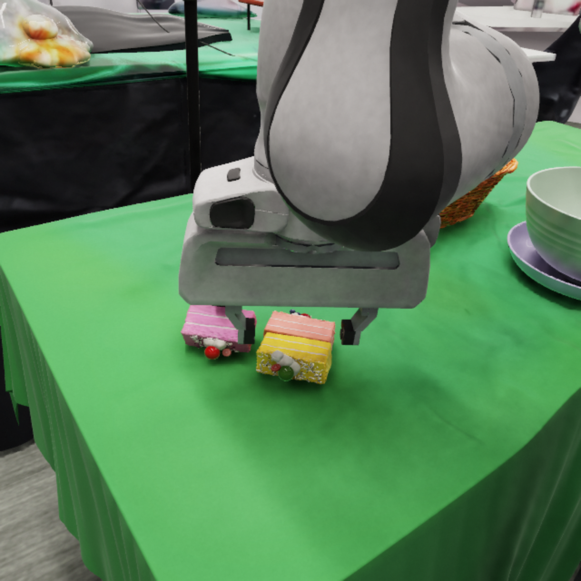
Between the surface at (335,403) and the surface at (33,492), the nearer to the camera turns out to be the surface at (335,403).
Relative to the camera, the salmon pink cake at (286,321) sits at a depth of 54.4 cm.
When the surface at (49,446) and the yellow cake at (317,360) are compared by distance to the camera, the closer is the yellow cake at (317,360).
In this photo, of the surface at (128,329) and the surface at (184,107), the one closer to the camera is the surface at (128,329).
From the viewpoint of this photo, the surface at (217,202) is 38.7 cm away.
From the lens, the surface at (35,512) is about 117.6 cm away.
